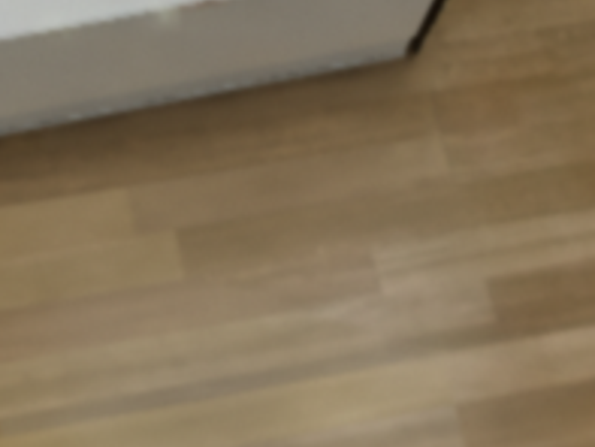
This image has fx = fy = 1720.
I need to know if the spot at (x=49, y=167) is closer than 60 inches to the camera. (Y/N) Y
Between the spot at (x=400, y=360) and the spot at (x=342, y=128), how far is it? 5.1 inches
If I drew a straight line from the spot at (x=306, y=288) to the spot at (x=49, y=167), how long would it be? 5.7 inches
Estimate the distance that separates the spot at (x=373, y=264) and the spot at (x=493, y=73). 5.2 inches
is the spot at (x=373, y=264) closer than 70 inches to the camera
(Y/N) Y
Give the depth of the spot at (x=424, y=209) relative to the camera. 35.3 inches
